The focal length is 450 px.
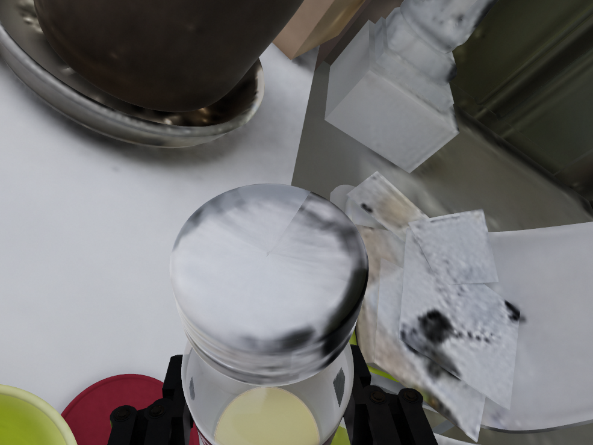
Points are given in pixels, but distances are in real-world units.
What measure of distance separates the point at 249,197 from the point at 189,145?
1.093ft

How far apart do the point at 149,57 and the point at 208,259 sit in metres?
0.307

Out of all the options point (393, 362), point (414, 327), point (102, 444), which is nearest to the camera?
point (102, 444)

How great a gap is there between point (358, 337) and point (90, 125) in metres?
0.578

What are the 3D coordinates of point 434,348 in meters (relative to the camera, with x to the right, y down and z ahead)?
(0.243, 0.223, 0.825)

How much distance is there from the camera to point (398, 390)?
79.7cm

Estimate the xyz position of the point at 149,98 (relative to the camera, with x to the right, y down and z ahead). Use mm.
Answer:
(-130, -109, 386)

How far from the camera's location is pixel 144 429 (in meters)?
0.134

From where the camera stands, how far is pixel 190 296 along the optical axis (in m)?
0.085

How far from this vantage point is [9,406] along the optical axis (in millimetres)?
181

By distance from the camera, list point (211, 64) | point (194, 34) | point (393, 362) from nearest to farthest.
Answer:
1. point (194, 34)
2. point (211, 64)
3. point (393, 362)

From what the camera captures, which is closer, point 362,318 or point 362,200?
point 362,318

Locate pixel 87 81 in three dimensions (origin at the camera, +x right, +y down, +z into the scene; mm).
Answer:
(-189, -128, 393)

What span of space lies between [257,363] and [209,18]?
0.302 meters

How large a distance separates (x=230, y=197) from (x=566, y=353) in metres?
1.038

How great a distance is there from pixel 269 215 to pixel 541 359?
1034 mm

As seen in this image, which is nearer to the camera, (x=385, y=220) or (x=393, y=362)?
(x=393, y=362)

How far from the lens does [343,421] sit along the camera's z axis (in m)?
0.702

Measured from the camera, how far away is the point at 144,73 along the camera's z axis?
1.181ft

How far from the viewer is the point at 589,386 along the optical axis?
2.859ft

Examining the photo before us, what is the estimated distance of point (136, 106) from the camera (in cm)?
41.2

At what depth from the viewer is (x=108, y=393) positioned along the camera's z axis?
0.906 ft
